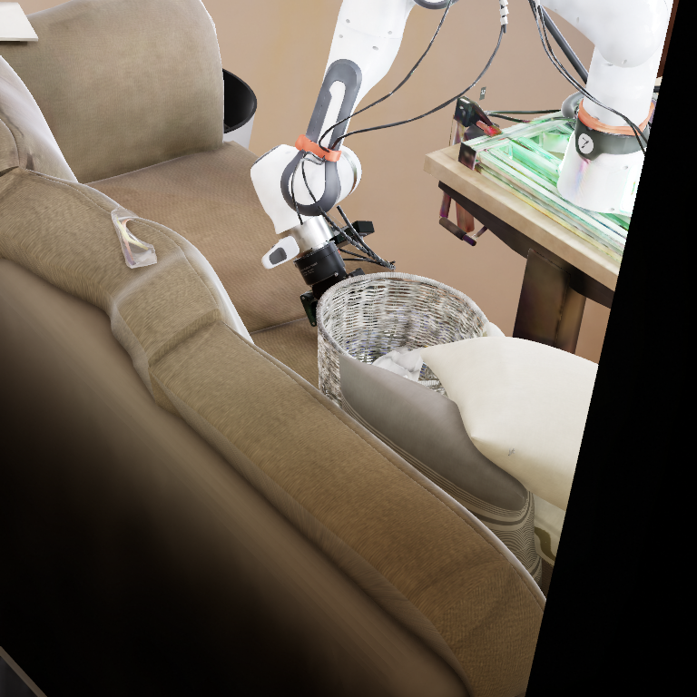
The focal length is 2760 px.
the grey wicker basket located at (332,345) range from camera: 4.23m
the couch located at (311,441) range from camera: 3.73m
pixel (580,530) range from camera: 2.78m
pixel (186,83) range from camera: 5.16m
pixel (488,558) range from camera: 3.50m
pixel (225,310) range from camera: 3.99m
